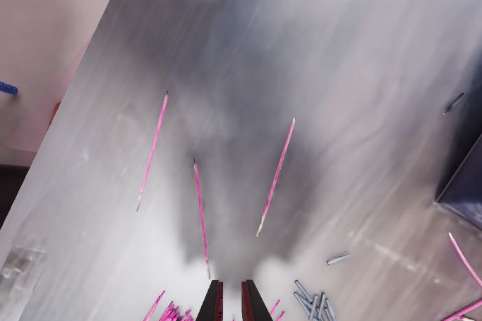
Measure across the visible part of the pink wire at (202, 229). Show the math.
Actual size ≈ 9.3 cm
Endpoints: (194, 157), (209, 279)
Size in pixels = √((209 - 194)² + (279 - 157)²) = 123 px
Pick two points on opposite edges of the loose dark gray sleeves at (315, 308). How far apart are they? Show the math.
Actual size ≈ 2.1 cm
Endpoints: (307, 314), (329, 300)
Size in pixels = √((329 - 307)² + (314 - 300)²) = 26 px
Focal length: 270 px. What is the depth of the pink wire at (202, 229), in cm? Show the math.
Depth = focal length × actual size / size in pixels = 270 × 9.3 / 123 = 20.4 cm
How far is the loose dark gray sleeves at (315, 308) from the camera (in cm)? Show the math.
Depth = focal length × actual size / size in pixels = 270 × 2.1 / 26 = 21.8 cm
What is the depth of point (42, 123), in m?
0.922
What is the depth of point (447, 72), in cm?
20.9
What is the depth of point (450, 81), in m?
0.209
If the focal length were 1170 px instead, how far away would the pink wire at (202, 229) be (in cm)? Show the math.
Depth = focal length × actual size / size in pixels = 1170 × 9.3 / 123 = 88.5 cm
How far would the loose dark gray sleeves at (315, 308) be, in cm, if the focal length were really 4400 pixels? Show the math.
Depth = focal length × actual size / size in pixels = 4400 × 2.1 / 26 = 355.4 cm
